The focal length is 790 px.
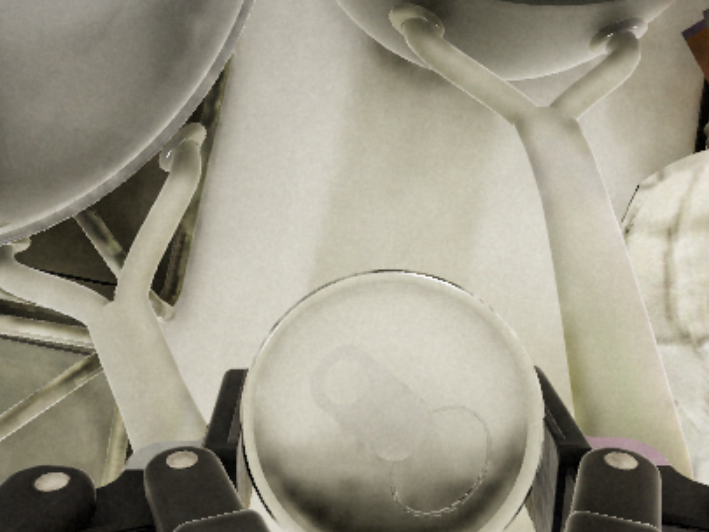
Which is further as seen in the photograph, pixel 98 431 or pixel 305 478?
pixel 98 431

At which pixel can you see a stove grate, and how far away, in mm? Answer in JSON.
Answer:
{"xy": [90, 366], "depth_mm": 252}

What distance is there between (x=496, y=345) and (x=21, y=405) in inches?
6.64

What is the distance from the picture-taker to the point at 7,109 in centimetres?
25.9

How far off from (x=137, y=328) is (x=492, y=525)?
98mm

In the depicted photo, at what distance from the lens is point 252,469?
13.8cm

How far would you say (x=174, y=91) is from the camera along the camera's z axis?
25.5 centimetres

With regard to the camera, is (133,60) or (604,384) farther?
(133,60)

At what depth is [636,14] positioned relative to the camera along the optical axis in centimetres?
23.9

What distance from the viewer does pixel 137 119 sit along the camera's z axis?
0.257 m

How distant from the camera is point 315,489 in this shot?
14.2 cm

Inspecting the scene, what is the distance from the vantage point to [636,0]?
0.224 m

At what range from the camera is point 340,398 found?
14.4 centimetres

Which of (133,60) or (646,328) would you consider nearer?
(646,328)

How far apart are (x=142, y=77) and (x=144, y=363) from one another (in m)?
0.115

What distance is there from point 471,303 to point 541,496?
3.6cm

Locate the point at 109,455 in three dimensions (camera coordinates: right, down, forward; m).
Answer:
(-0.086, 0.067, 0.275)

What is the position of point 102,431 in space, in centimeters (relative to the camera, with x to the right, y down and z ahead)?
(-9.4, 6.2, 29.0)
